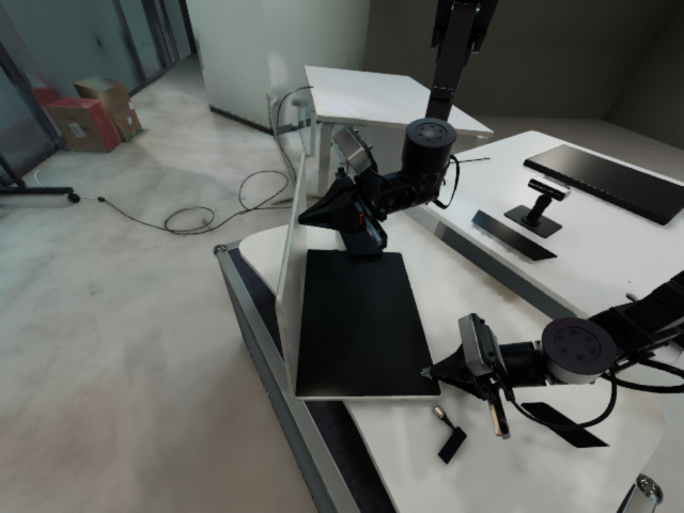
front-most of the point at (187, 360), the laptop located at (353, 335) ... The laptop located at (353, 335)
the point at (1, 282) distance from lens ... 51.6 inches
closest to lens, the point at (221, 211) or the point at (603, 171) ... The point at (603, 171)
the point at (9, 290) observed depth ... 50.5 inches
